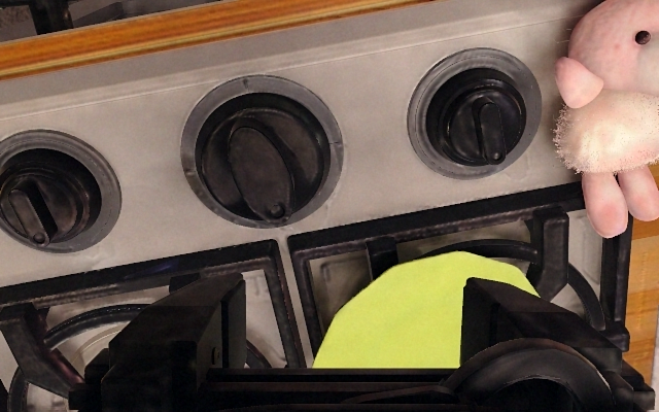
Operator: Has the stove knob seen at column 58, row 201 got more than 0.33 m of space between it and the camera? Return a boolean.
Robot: false
